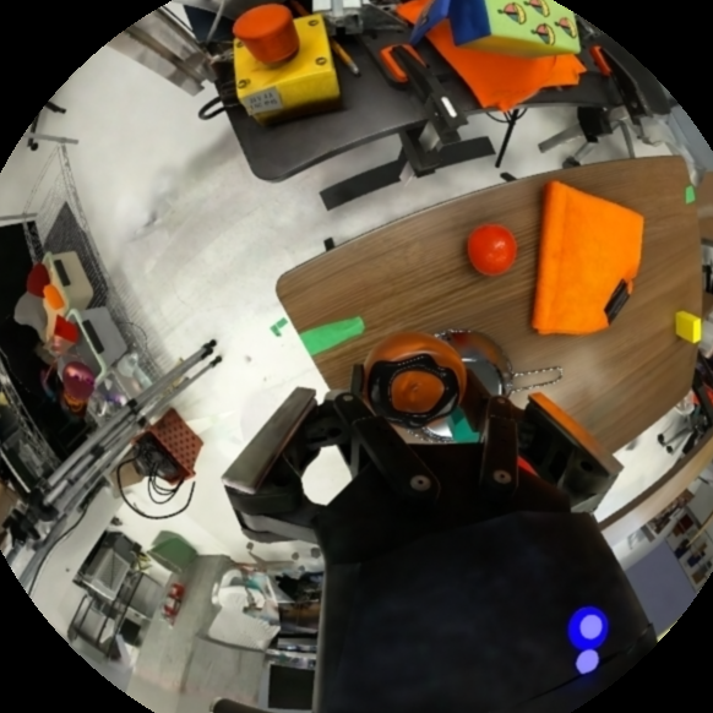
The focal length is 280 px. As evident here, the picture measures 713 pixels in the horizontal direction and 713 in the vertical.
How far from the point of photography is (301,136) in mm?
186

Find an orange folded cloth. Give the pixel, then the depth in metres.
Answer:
(575, 293), 0.213 metres

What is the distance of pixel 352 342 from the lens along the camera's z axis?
0.862ft

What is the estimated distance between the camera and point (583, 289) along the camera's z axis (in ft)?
0.687

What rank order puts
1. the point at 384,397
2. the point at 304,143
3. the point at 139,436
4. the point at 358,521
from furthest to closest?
the point at 139,436 > the point at 304,143 > the point at 384,397 > the point at 358,521

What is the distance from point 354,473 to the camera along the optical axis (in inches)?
4.17

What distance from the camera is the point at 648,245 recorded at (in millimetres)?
194

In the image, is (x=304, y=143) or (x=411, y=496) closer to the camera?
(x=411, y=496)

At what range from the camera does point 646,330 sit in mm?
237

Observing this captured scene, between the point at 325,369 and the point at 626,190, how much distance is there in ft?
1.348

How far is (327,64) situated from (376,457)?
23.8 centimetres

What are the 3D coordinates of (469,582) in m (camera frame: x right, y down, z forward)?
(0.017, 0.033, 0.030)

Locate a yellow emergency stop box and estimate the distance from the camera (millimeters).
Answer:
[272,61], 111 millimeters

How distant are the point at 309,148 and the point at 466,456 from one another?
24.6 cm

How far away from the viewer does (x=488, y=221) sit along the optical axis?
0.212 m

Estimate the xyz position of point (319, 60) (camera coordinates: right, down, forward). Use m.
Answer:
(-0.027, -0.203, 0.115)

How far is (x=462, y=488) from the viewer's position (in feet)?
0.245

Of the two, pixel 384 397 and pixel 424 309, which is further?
pixel 424 309

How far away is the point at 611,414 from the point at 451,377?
1.210 ft
